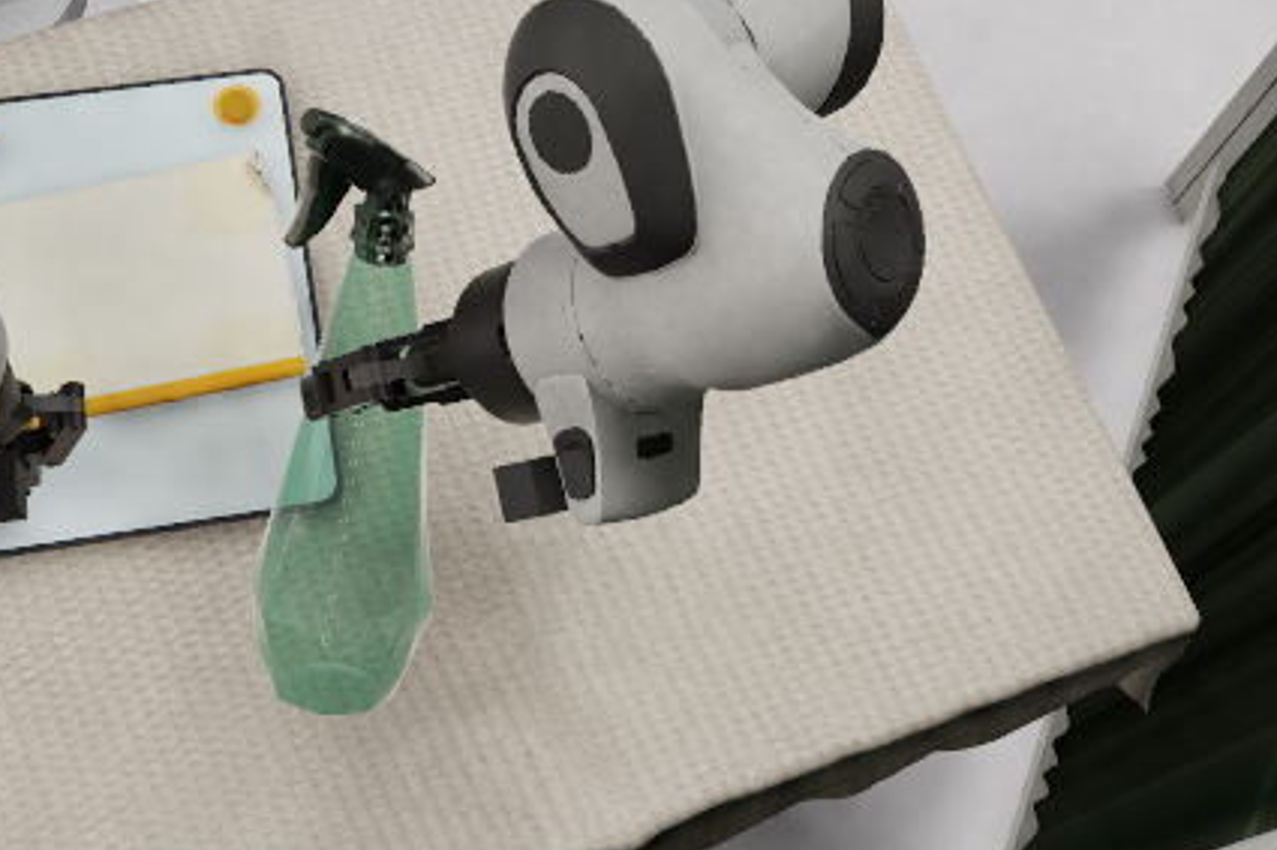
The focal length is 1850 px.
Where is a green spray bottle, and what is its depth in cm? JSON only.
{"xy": [320, 578], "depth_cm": 92.9}
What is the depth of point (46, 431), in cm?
97.8
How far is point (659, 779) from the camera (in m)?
1.062
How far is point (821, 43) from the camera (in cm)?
74.4
